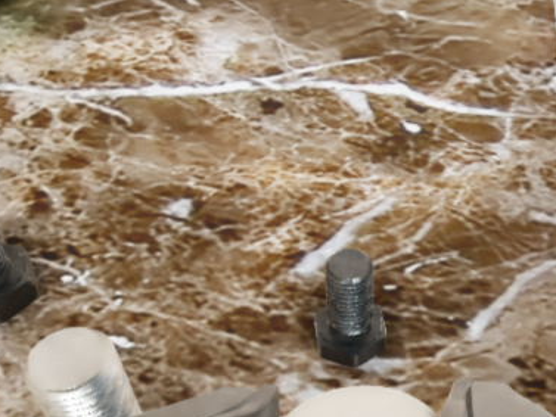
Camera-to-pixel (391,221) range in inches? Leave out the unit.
9.6
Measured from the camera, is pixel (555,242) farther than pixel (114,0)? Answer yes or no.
No.
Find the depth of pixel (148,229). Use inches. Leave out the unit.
9.8
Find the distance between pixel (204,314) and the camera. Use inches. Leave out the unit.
8.8
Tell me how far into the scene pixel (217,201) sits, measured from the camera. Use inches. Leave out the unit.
10.0
